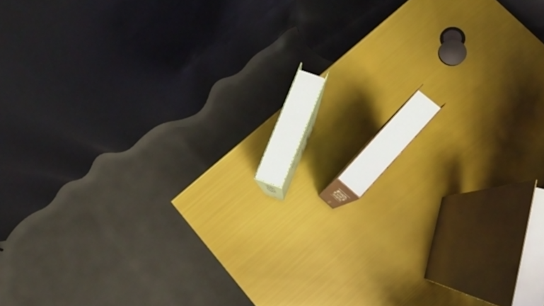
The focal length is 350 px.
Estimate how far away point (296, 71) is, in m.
1.54
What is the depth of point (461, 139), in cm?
71.2
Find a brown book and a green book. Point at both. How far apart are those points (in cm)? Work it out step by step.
Brown book: at (492, 234), depth ≈ 50.1 cm
Green book: at (309, 89), depth ≈ 47.3 cm
Offset in the image plane ≈ 33.5 cm
Depth offset = 50.1 - 47.3 = 2.8 cm
Distance = √(offset in the image plane² + depth offset²) = √(33.5² + 2.8²) = 33.6 cm
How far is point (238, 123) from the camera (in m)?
1.53
